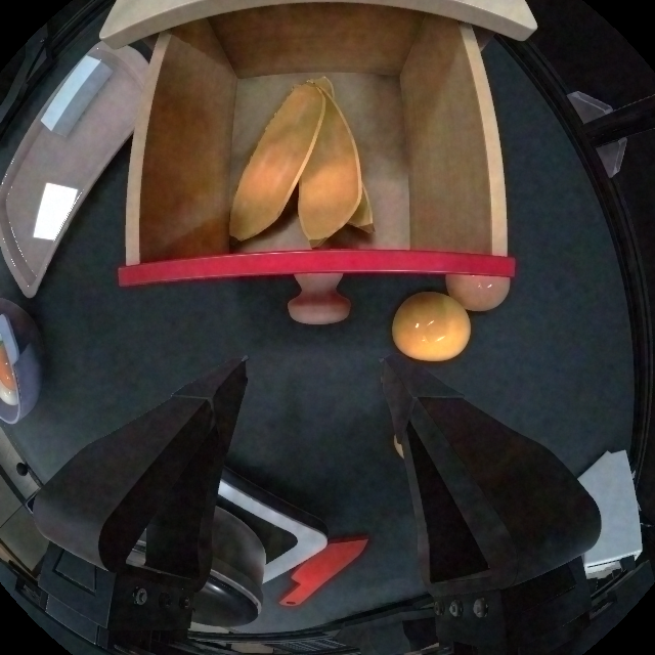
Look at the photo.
(1) Length of the straight line joining point (x=262, y=180) and the red knife at pixel (x=315, y=576) (cm)? Format: JSON
Solution: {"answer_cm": 35.2}
(2) Ranking the red knife at pixel (x=315, y=576) and point (x=291, y=269) by distance from the camera, which comes out farther? Format: JSON
Solution: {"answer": "red knife at pixel (x=315, y=576)"}
(3) Which is the more faraway one, point (x=262, y=180) or point (x=148, y=224)? Format: JSON
Solution: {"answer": "point (x=262, y=180)"}
(4) Depth reading at point (x=331, y=278) (cm)? Format: JSON
Solution: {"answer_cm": 10.2}
(5) depth from camera for point (x=394, y=29)
(in cm) Format: JSON
Solution: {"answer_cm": 7.9}
(6) distance camera point (x=205, y=525)
(in cm) Format: JSON
Solution: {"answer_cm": 6.3}
(7) distance camera point (x=576, y=450)
(in cm) Format: JSON
Solution: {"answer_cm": 20.1}
